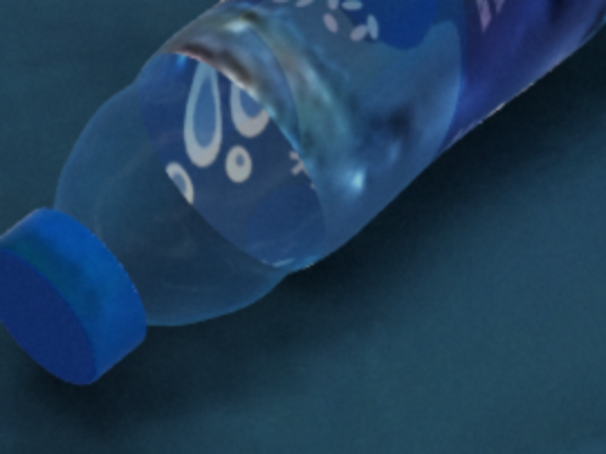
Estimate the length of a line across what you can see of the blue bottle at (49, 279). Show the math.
True span: about 4.0 cm
Opposite edges: (9, 230), (117, 361)
Span in pixels = sqrt((117 - 9)^2 + (361 - 230)^2) = 170 px
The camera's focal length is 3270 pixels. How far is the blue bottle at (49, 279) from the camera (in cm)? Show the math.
Depth = focal length * true span / span in pixels = 3270 * 4.0 / 170 = 76.9 cm
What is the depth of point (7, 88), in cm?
88.2
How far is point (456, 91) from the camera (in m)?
0.825
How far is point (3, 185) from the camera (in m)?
0.858
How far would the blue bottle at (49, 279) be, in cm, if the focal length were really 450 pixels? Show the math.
Depth = focal length * true span / span in pixels = 450 * 4.0 / 170 = 10.6 cm
